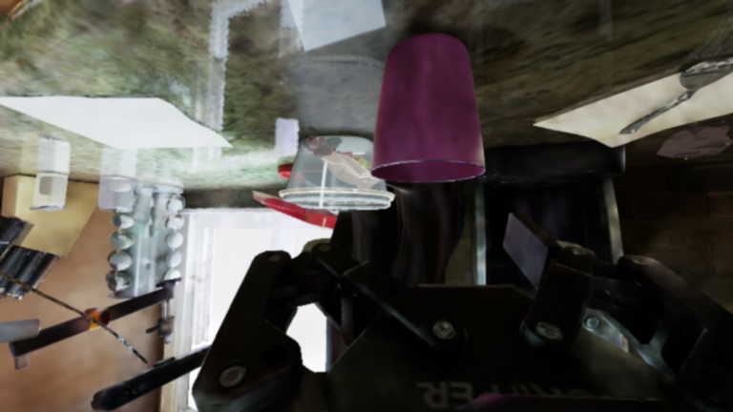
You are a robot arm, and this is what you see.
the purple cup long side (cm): 10.5
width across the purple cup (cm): 6.1
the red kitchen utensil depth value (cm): 32.6
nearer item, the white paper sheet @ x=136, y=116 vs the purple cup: purple cup
